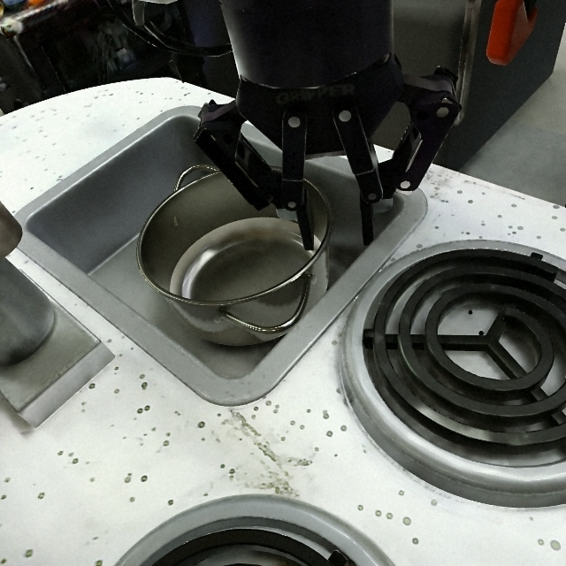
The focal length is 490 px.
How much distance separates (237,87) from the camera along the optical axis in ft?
4.88

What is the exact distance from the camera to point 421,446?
0.651ft

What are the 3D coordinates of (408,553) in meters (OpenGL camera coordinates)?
(0.047, -0.101, -0.185)

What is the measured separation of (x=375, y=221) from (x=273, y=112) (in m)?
0.12

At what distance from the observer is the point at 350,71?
20.8cm

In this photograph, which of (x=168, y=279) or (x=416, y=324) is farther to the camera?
(x=168, y=279)

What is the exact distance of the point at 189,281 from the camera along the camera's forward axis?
1.257 ft

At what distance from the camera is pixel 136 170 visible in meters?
0.41

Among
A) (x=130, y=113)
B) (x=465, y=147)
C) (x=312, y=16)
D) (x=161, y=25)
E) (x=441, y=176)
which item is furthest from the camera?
(x=161, y=25)

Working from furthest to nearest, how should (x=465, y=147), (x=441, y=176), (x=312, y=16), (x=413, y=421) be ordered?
(x=465, y=147) → (x=441, y=176) → (x=413, y=421) → (x=312, y=16)

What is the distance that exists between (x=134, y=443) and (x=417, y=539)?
0.428ft

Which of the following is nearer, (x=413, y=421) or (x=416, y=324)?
(x=413, y=421)

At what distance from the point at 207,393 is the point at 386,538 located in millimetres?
102

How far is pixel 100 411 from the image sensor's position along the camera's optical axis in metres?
0.25

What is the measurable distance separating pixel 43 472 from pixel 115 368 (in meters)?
0.06

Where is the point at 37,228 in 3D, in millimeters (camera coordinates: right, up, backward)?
(-182, 40, -366)

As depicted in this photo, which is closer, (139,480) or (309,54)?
(309,54)

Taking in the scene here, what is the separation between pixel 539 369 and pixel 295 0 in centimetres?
17.4

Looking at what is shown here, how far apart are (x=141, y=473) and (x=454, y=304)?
0.16 m

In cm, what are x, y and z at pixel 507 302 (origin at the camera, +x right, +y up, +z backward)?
(10.6, -0.9, -23.4)

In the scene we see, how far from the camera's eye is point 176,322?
362 mm

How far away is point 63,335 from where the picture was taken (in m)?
0.26

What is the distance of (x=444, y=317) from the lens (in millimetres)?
238
